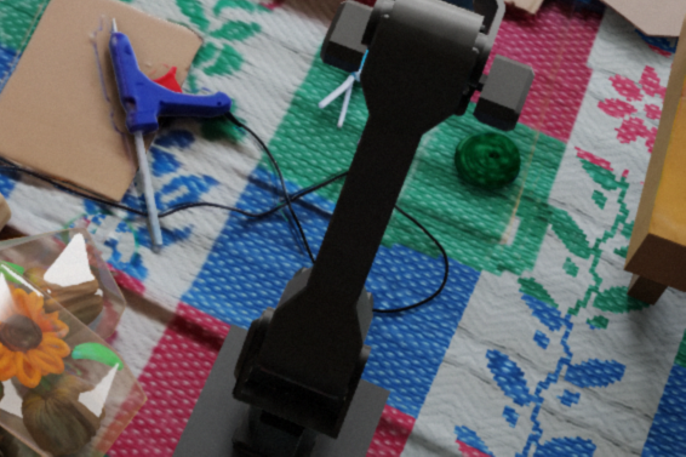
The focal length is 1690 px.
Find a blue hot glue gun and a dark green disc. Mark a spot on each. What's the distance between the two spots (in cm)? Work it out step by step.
Blue hot glue gun: pixel (155, 93), depth ≈ 168.2 cm
Dark green disc: pixel (485, 161), depth ≈ 169.7 cm
Offset across the image ≈ 33.8 cm
Depth offset = 169.7 - 168.2 = 1.5 cm
Straight-line distance = sqrt(offset across the image^2 + depth offset^2) = sqrt(33.8^2 + 1.5^2) = 33.8 cm
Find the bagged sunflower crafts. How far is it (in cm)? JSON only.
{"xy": [0, 321], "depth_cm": 146.7}
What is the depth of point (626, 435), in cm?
156.6
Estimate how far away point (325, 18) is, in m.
1.791
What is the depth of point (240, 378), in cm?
125.0
